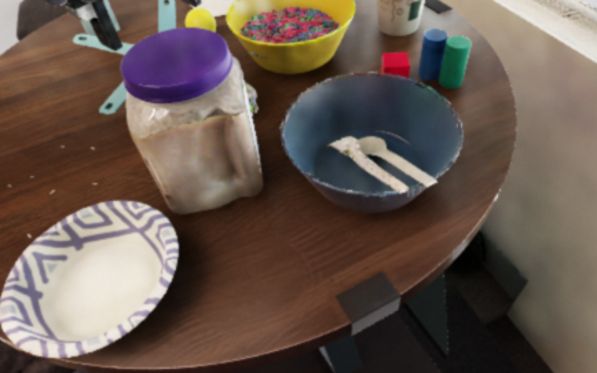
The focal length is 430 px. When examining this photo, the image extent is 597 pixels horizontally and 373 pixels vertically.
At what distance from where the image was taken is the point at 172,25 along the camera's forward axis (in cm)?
57.7

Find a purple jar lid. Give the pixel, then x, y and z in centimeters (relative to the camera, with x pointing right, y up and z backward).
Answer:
(200, 61), at (-8.1, 10.3, -35.4)

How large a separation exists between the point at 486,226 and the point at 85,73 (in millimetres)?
1298

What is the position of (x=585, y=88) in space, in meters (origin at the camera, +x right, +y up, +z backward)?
(0.623, 0.212, -0.919)

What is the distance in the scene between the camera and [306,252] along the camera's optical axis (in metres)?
0.405

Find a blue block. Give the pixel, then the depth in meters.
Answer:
(433,46), 0.518 meters

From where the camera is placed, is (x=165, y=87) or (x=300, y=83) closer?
(x=165, y=87)

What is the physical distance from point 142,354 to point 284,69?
1.257 feet

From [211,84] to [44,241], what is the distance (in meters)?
0.214

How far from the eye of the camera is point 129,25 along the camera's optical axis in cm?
72.1

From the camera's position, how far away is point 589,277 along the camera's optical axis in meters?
1.107

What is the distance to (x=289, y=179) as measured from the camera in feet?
1.530

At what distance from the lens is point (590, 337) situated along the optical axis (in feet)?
3.888

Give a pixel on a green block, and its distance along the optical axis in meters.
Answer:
(451, 75), 0.527 meters

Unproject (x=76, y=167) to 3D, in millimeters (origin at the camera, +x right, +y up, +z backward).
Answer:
(-260, 23, -507)

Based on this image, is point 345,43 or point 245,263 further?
point 345,43

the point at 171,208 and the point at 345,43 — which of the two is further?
the point at 345,43

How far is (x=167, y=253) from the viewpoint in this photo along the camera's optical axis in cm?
37.4

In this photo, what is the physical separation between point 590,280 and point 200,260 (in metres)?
1.118

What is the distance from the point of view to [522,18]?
3.299 feet
